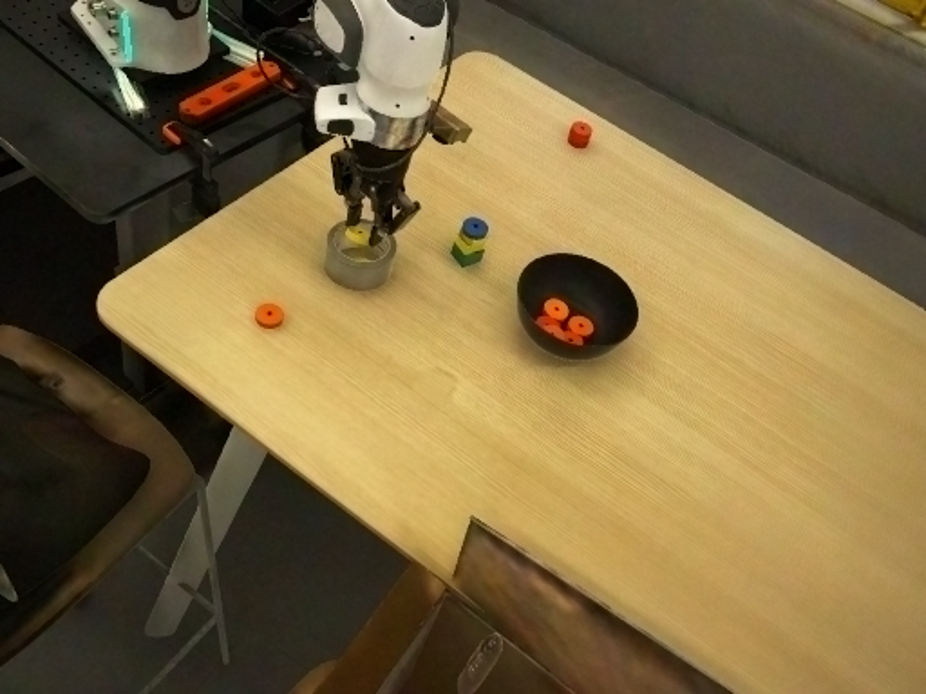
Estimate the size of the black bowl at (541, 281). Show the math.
Real size ≈ 17.4 cm
Opposite edges: (530, 262), (616, 348)
Size in the image = √((616 - 530)² + (348 - 262)²) = 122 px
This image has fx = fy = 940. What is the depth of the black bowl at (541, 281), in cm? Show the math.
Depth = focal length · real size / size in the image = 940 · 17.4 / 122 = 134.1 cm
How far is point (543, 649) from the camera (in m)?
1.009
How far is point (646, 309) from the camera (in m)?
1.393
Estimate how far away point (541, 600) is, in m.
0.997
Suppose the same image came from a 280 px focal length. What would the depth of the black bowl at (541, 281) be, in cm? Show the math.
Depth = focal length · real size / size in the image = 280 · 17.4 / 122 = 39.9 cm
